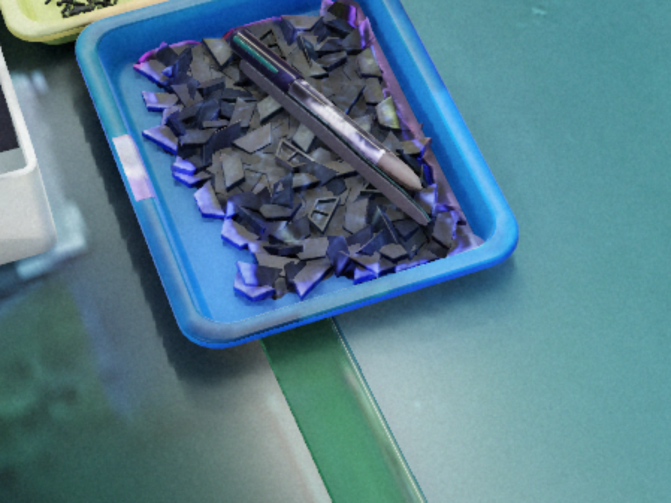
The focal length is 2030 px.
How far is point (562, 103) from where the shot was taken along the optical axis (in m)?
1.108

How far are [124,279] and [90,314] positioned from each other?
0.027 metres

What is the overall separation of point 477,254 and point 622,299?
0.260 ft

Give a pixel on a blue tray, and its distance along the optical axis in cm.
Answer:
(108, 52), 112.1 cm

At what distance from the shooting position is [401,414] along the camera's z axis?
989 mm

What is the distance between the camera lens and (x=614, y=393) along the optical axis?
0.992 meters

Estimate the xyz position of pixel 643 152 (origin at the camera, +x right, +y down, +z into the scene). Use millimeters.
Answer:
(165, -53, 1085)

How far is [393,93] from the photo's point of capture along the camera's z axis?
1107 mm

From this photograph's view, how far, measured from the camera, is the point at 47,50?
3.777 feet

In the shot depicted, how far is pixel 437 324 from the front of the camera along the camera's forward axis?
1.021 metres

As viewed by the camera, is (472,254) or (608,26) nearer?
(472,254)

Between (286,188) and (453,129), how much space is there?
0.306 feet

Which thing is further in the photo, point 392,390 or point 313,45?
point 313,45

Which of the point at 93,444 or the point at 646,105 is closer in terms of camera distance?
the point at 93,444

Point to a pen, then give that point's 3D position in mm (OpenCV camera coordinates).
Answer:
[381,160], at (24, -48, 1060)

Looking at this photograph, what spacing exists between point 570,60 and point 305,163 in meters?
0.168

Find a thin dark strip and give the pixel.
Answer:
(280, 94)

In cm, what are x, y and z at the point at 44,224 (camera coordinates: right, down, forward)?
(-14.9, -1.4, 104.5)

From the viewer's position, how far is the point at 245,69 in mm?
1110

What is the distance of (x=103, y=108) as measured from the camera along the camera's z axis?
3.545 feet
